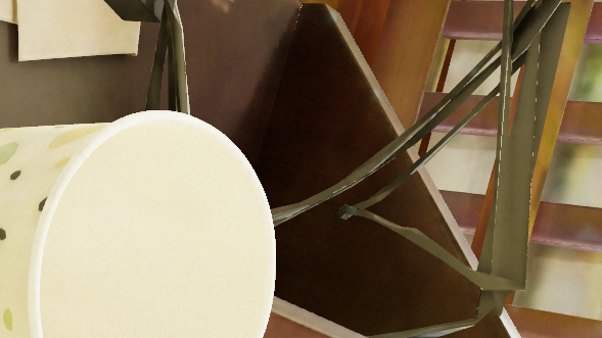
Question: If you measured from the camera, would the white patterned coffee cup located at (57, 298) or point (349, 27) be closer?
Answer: The white patterned coffee cup located at (57, 298).

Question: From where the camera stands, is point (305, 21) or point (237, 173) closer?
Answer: Point (237, 173).

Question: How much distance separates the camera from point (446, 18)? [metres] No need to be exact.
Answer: 1.57m.

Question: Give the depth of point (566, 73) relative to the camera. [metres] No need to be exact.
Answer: 1.40m.

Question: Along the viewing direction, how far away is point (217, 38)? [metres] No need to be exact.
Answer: 0.93m.

